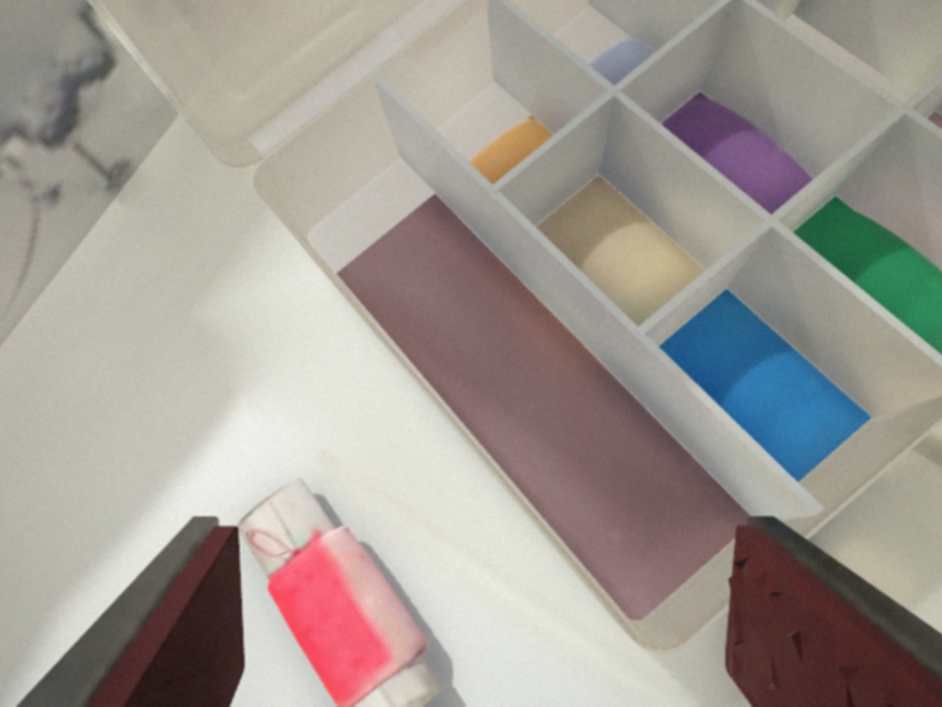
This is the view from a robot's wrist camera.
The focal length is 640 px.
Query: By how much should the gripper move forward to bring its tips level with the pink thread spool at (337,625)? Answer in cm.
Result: 3.6
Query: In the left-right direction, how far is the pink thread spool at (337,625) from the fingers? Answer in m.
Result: left 0.024
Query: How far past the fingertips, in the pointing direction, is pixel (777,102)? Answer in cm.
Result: 6.7
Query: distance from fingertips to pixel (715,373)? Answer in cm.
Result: 7.2
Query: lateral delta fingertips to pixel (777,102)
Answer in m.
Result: right 0.070
